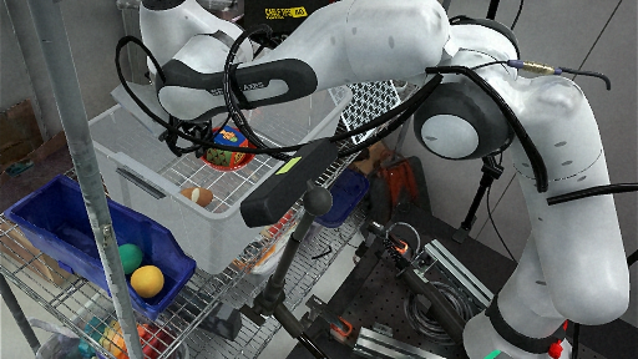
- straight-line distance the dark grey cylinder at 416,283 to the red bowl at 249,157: 565mm
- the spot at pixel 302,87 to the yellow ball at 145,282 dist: 606mm
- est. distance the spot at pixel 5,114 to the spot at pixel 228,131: 939mm
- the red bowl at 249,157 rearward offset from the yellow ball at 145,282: 338mm
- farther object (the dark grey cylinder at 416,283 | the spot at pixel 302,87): the dark grey cylinder at 416,283
